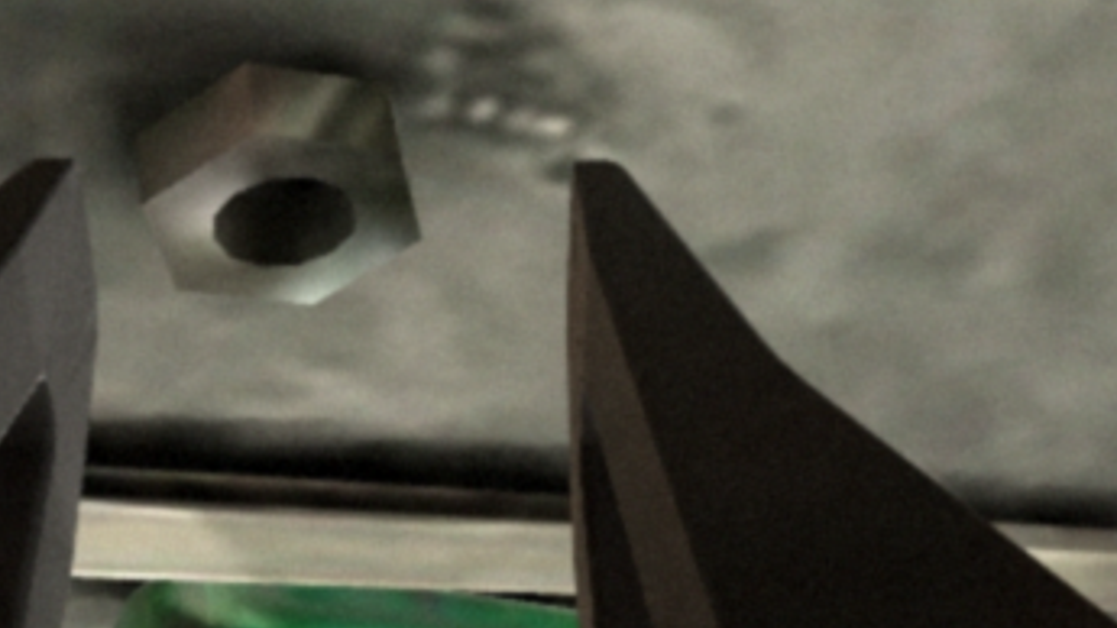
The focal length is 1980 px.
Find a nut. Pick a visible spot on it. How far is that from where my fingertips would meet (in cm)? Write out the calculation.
Where the fingertips would meet: at (329, 233), depth ≈ 13.0 cm
Nut: at (318, 254), depth ≈ 13.7 cm
Forward = object depth - fingertip depth = 13.7 - 13.0 = 0.7 cm
Right of the fingertips ≈ -0.1 cm
Down from the fingertips ≈ 0.2 cm
Total distance = sqrt(forward^2 + right^2 + down^2) = sqrt(0.7^2 + (-0.1)^2 + 0.2^2) = 0.7 cm
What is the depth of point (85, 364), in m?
0.129
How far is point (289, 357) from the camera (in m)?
0.158
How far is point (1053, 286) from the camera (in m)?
0.160
